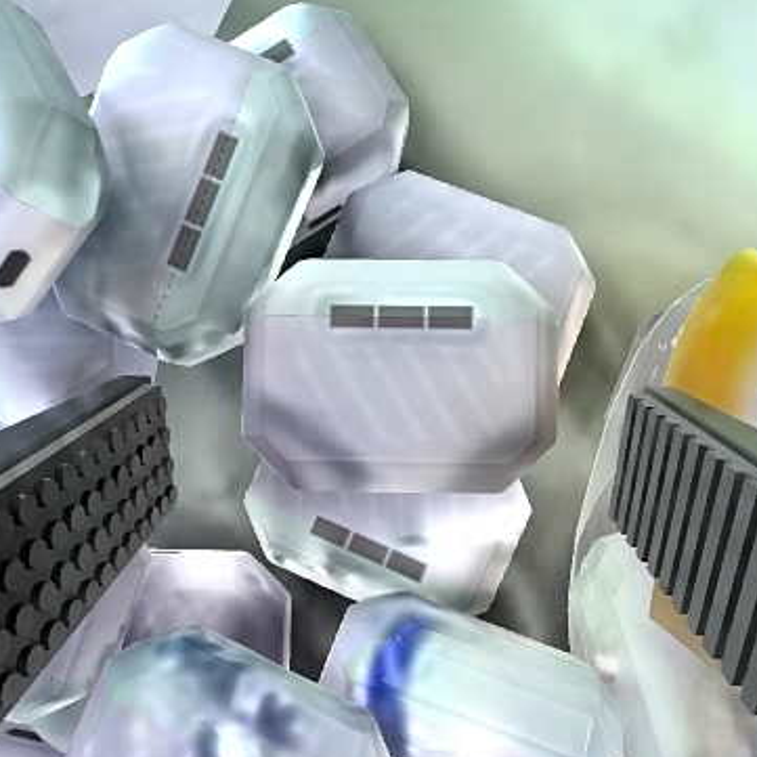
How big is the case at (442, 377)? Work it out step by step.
Real span ≈ 5.7 cm
Edge pixels: (243, 377), (557, 377)
Span in pixels = 557 - 243 = 314 px
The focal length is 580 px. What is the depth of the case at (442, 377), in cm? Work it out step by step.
Distance = focal length · real span / span in pixels = 580 · 5.7 / 314 = 10.5 cm
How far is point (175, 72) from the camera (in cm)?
10.3
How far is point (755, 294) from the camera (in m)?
0.102
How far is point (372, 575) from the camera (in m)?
0.122
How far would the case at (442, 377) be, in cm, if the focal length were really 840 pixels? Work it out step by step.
Distance = focal length · real span / span in pixels = 840 · 5.7 / 314 = 15.2 cm
